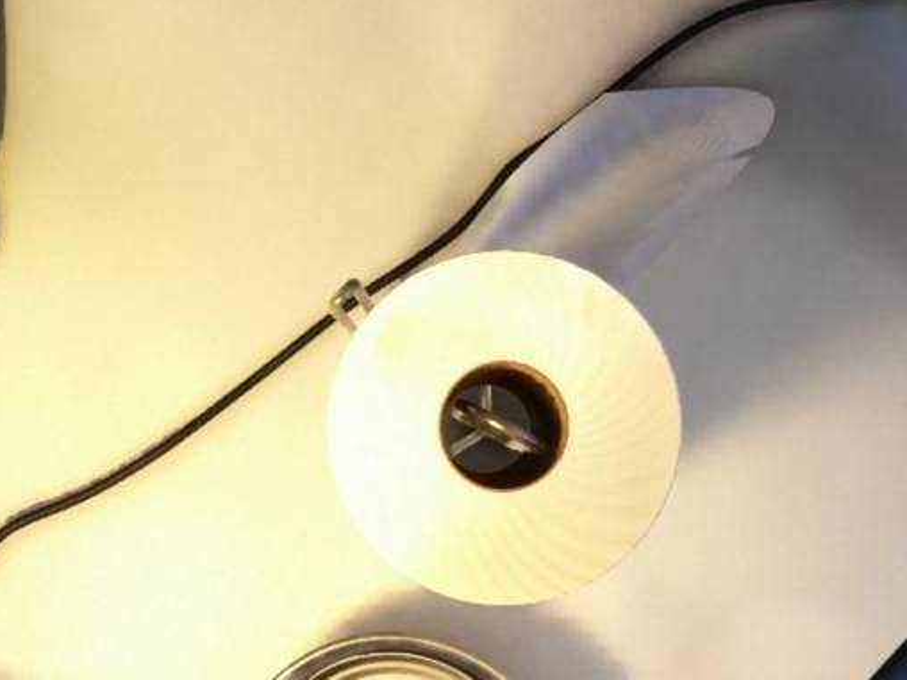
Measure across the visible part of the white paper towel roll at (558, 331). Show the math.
Real size ~ 9.1 cm
Endpoints: (395, 287), (671, 362)
Size in the image = sqrt((671 - 395)**2 + (362 - 287)**2) = 286 px
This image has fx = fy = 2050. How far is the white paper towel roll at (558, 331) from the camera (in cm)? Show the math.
Depth = focal length * real size / size in the image = 2050 * 9.1 / 286 = 65.2 cm
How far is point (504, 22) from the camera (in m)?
0.956
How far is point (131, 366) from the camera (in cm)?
95.8
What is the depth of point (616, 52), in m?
0.948
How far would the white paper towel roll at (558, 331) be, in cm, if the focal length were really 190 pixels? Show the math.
Depth = focal length * real size / size in the image = 190 * 9.1 / 286 = 6.0 cm
